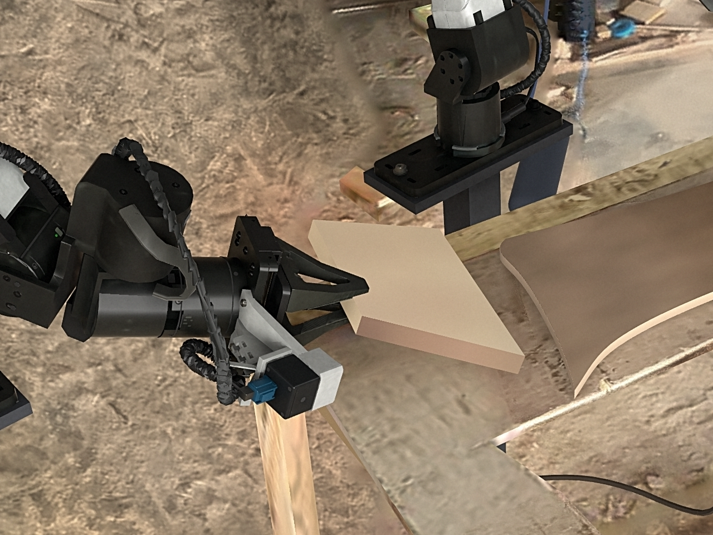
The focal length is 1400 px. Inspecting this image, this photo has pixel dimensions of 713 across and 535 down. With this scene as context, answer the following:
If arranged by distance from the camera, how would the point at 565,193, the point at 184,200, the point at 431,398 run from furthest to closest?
the point at 565,193
the point at 431,398
the point at 184,200

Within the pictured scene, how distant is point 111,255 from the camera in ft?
2.974

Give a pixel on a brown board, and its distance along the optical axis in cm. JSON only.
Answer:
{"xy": [582, 264], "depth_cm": 114.0}

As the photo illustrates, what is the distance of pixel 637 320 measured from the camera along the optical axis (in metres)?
1.080

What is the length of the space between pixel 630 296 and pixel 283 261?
0.293 metres

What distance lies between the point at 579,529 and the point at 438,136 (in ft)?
1.810

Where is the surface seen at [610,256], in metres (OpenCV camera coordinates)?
(0.208, -0.009, 1.145)

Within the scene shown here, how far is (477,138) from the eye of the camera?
1.362 m

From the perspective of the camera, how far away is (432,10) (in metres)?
1.305

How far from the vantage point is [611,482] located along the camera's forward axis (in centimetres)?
195.9

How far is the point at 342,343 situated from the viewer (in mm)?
1098

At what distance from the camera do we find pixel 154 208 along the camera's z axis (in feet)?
2.909

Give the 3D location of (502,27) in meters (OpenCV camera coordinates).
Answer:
(0.135, -0.222, 1.293)

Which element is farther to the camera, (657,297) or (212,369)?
(657,297)

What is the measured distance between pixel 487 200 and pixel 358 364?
0.396 metres

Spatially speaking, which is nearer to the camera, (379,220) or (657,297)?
(657,297)

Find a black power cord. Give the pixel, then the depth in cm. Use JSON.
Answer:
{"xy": [555, 478], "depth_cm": 197.7}

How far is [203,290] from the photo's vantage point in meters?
0.869

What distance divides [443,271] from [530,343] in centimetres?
8.8
